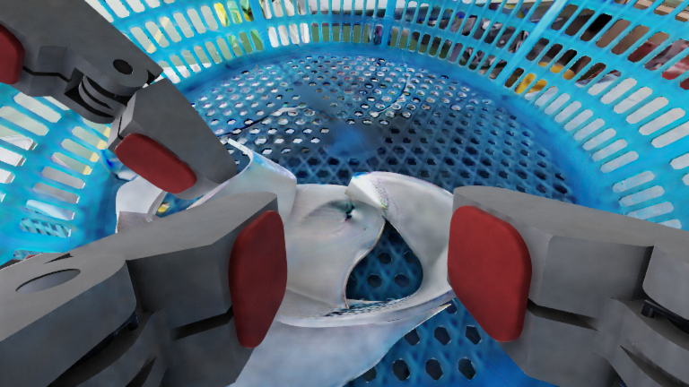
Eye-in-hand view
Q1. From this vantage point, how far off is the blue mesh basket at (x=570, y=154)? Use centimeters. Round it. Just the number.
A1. 22

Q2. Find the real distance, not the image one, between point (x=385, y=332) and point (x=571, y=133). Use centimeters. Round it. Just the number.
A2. 26

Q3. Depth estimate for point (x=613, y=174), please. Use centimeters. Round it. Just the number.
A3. 19

